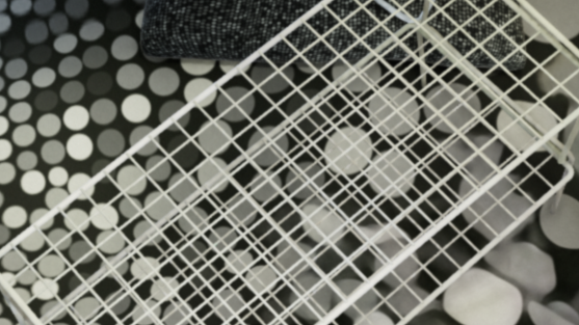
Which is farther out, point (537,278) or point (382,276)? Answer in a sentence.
Point (537,278) is more distant.

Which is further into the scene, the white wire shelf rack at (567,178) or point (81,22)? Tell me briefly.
Looks like point (81,22).

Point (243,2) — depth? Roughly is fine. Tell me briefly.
Close to 1.8m.

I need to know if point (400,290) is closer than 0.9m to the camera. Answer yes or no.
no

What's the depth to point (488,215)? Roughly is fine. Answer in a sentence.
I'd say 1.7m.

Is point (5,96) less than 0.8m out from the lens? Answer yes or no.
no

